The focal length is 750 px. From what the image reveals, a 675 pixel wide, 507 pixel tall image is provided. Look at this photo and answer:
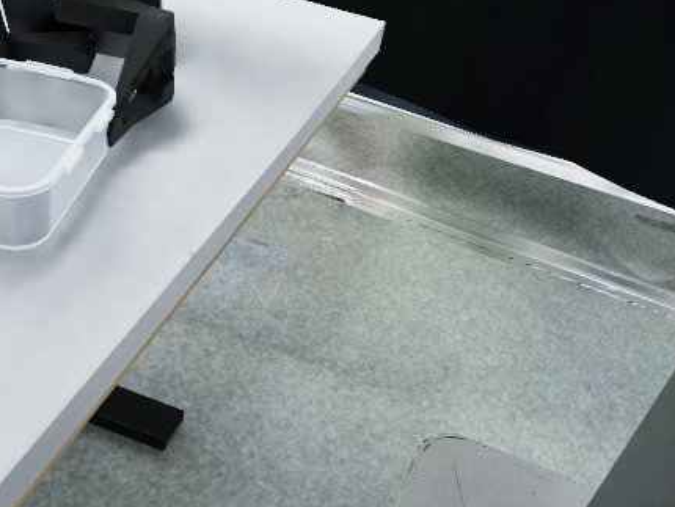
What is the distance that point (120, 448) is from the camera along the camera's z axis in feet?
3.453

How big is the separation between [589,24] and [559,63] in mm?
85

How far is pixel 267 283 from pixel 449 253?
0.403 m

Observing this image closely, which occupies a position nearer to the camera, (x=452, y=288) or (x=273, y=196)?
(x=452, y=288)

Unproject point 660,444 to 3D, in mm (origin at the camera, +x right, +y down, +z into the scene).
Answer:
(194, 115, 442)

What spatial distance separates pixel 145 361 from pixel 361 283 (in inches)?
16.94

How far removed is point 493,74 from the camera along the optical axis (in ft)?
4.569

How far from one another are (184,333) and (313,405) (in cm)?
24.5

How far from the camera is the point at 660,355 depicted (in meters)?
1.411

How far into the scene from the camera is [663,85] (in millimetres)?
1286

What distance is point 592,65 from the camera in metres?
1.325

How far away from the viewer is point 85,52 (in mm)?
494

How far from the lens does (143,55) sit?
45.1 cm

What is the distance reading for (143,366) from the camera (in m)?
1.169

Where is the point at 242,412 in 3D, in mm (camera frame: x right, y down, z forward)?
(-140, 235, 1135)

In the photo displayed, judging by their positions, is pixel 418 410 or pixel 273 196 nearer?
pixel 418 410

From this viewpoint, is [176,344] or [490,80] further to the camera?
[490,80]
